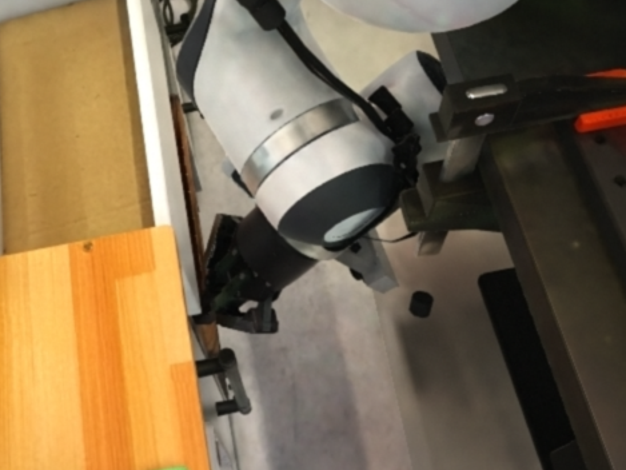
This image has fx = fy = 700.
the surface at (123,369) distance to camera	456 mm.
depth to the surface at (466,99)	335 mm.
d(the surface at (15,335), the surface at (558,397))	711 mm.
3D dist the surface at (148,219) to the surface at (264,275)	112 mm.
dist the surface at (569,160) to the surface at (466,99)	76 mm.
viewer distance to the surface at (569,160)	372 mm.
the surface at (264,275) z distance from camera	610 mm.
